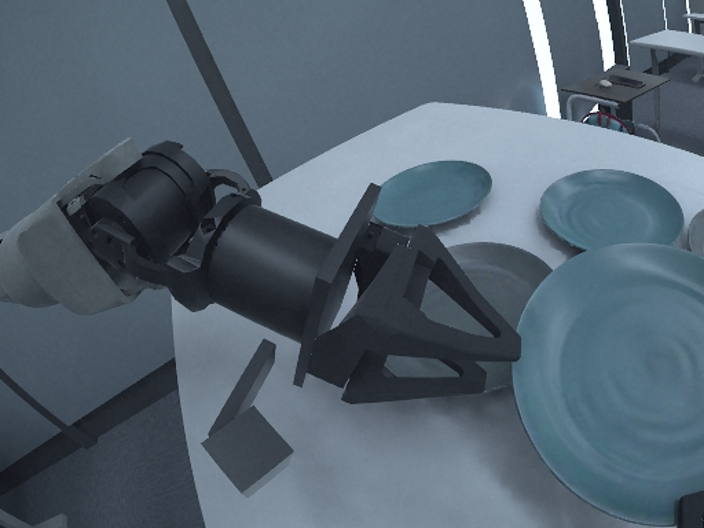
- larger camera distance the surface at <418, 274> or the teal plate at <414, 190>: the teal plate at <414, 190>
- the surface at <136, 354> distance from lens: 127.0 cm
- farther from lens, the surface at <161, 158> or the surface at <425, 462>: the surface at <425, 462>
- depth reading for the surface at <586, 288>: 19.6 cm
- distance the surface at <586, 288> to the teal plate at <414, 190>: 36.9 cm
